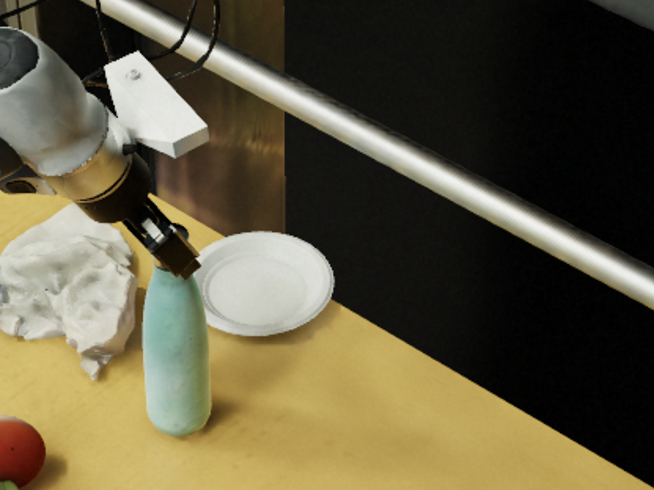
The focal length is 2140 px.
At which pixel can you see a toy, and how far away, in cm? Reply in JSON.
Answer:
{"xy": [3, 440], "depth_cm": 215.6}

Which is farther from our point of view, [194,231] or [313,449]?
[194,231]

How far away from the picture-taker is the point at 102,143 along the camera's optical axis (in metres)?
1.92

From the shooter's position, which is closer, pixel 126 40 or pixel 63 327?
pixel 63 327

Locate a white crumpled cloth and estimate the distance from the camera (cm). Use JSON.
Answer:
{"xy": [73, 283], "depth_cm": 234.7}

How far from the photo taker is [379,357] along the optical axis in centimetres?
234.9

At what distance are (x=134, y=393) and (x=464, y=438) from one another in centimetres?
35.8

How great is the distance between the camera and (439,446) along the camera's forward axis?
7.392 ft

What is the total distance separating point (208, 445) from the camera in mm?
2251

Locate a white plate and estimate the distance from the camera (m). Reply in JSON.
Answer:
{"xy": [275, 291], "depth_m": 2.421}

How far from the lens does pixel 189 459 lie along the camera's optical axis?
2.24 metres

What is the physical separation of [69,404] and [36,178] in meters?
0.42

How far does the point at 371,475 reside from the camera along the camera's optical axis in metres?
2.22

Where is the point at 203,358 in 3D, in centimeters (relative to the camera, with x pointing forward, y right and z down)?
(219.3, -12.7, 11.7)

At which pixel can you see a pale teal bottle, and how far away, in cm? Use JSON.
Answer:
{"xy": [167, 347], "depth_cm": 216.2}

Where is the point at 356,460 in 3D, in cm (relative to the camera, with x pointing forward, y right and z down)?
(223.7, 3.0, 22.6)

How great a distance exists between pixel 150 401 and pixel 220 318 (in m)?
0.17

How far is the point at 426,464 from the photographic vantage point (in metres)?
2.23

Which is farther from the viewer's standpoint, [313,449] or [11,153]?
[313,449]

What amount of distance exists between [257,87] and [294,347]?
1.003 ft

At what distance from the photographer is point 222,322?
2362mm
